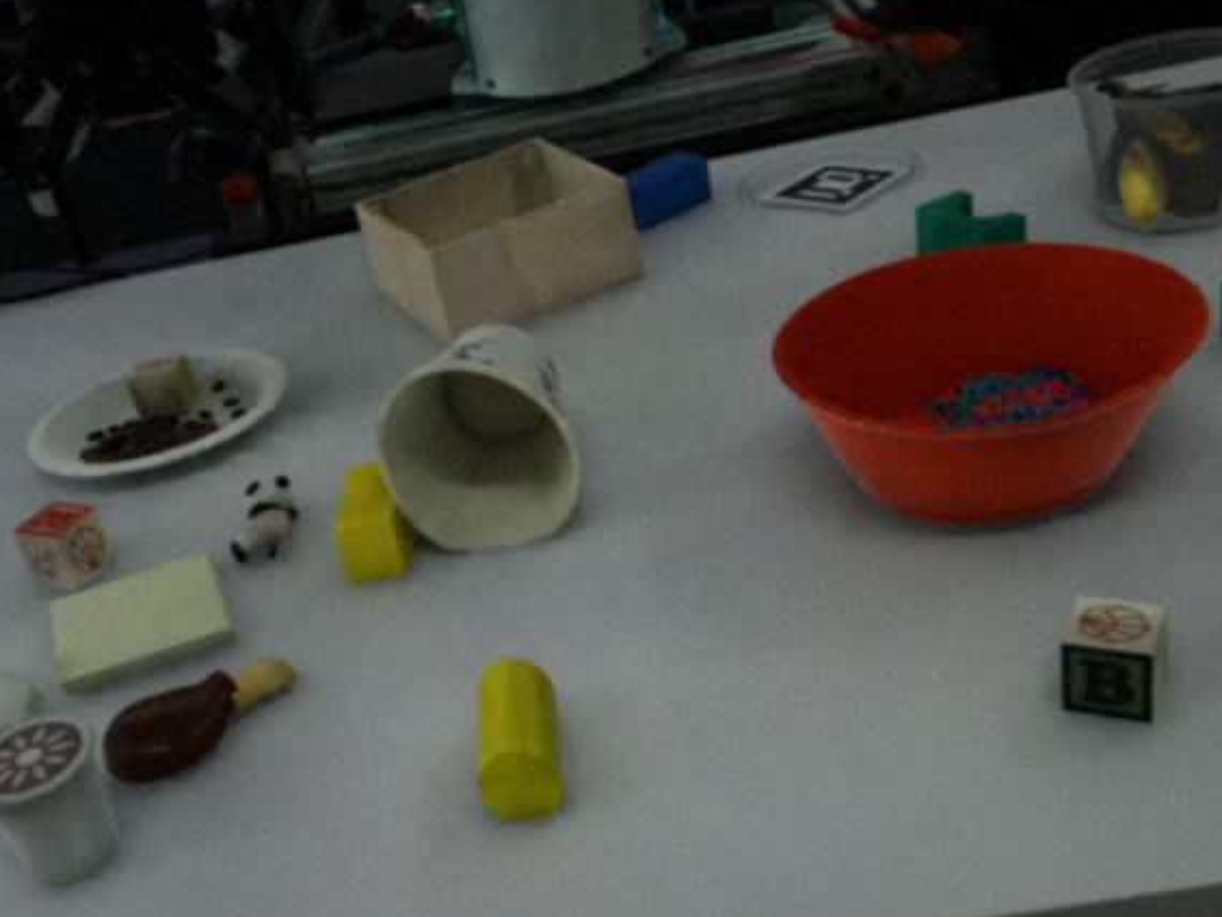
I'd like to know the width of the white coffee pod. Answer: Approximately 40mm
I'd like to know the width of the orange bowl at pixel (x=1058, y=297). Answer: Approximately 156mm
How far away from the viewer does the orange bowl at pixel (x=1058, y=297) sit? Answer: Approximately 750mm
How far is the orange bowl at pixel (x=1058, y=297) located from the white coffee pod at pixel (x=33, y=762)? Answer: Approximately 486mm
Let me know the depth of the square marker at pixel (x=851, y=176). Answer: Approximately 1064mm
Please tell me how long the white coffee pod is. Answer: Approximately 62mm
